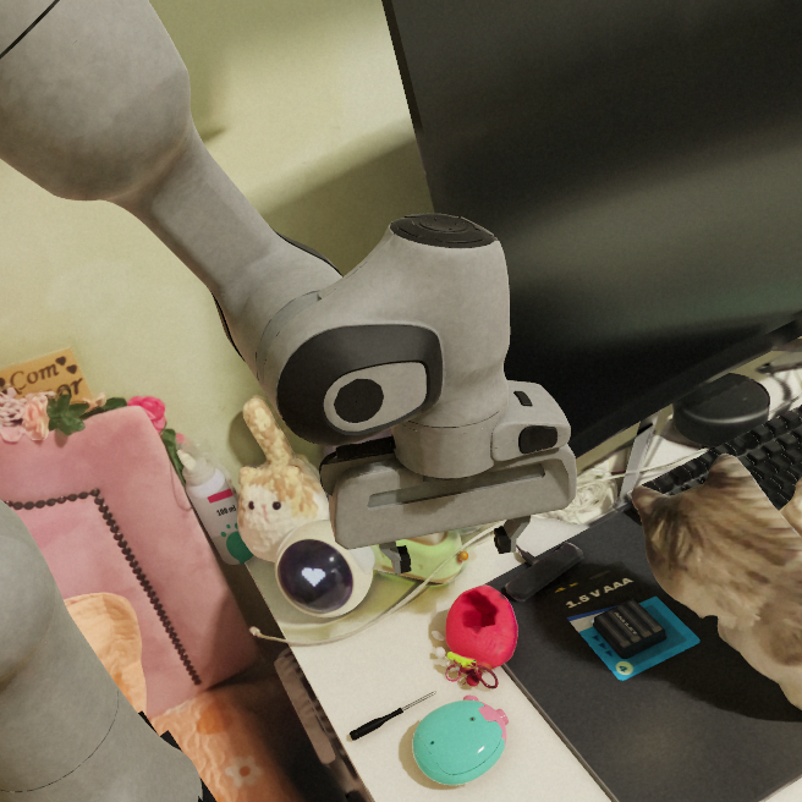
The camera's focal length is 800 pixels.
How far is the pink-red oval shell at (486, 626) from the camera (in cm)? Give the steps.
True size ≈ 7.0 cm
Endpoints: (445, 626), (518, 626)
Apparent size = 518 − 445 = 73 px
Depth = focal length × true size ÷ apparent size = 800 × 7.0 ÷ 73 = 76.7 cm
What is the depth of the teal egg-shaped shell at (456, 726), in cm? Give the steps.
True size ≈ 6.0 cm
Endpoints: (443, 705), (480, 764)
Apparent size = √((480 − 443)² + (764 − 705)²) = 70 px
Depth = focal length × true size ÷ apparent size = 800 × 6.0 ÷ 70 = 68.6 cm
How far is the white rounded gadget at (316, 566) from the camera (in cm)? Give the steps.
True size ≈ 10.0 cm
Endpoints: (281, 543), (364, 597)
Apparent size = √((364 − 281)² + (597 − 543)²) = 99 px
Depth = focal length × true size ÷ apparent size = 800 × 10.0 ÷ 99 = 80.8 cm
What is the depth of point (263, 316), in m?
0.534
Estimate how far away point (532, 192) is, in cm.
64.4
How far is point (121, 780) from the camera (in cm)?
59.7
